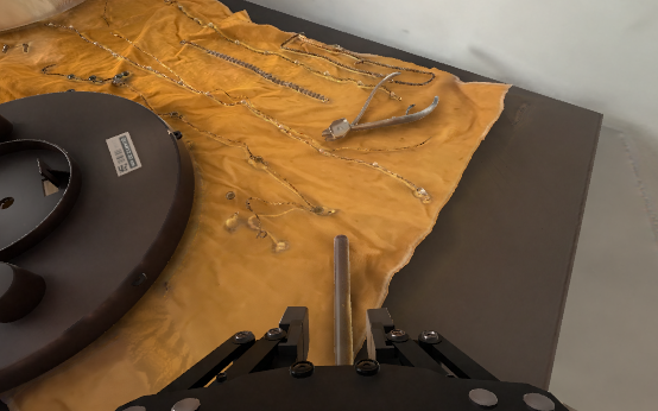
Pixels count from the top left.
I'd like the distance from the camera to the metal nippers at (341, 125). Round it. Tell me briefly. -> That's 24 cm.
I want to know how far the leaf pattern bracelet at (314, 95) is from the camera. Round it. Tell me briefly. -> It's about 27 cm away.
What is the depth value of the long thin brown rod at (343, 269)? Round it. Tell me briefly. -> Looks like 18 cm.
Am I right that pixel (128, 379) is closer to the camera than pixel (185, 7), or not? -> yes
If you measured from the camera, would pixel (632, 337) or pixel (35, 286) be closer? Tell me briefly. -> Closer: pixel (35, 286)
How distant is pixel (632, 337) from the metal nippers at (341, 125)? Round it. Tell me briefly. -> My estimate is 54 cm.
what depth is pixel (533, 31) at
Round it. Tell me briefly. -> Its depth is about 26 cm.
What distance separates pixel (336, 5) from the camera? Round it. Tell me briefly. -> Close to 33 cm.
